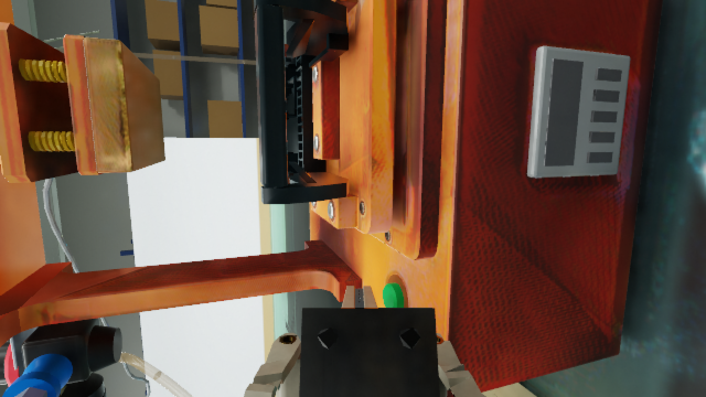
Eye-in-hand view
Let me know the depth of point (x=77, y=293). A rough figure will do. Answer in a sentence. Along the camera's viewing axis, point (x=77, y=293) is 0.23 m out.
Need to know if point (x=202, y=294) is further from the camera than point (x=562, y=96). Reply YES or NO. YES
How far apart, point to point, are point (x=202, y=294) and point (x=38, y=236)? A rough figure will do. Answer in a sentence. As the crow flies, point (x=202, y=294) to point (x=38, y=236) is 0.14 m.
